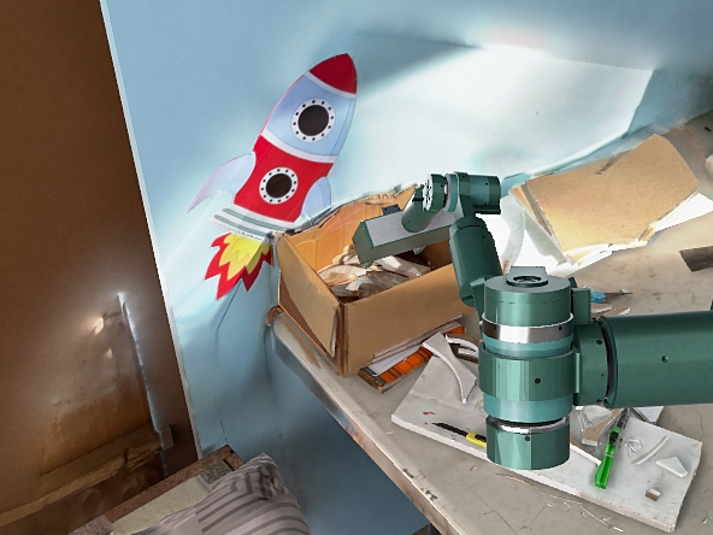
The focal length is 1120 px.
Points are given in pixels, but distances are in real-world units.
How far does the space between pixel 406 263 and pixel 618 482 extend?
530mm

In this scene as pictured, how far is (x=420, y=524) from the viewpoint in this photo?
2494mm

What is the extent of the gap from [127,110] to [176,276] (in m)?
0.300

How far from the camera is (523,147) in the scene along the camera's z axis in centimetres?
211.4

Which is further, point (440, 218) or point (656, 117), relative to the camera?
point (656, 117)

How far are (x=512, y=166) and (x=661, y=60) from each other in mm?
413

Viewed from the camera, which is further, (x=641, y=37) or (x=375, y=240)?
(x=641, y=37)

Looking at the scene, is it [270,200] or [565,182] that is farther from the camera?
[565,182]

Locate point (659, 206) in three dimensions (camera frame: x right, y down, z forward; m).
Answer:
(0.552, -0.111, 2.022)

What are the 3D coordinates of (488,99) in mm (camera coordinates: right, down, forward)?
(237, -302, 1997)

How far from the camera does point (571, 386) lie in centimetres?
95.0

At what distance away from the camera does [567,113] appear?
2.146 metres

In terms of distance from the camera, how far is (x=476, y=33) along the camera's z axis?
190.5 cm

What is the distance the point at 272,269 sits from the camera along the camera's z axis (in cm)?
188.0

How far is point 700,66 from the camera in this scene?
2330 mm

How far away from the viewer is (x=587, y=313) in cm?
96.2

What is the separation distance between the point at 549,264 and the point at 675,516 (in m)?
0.553
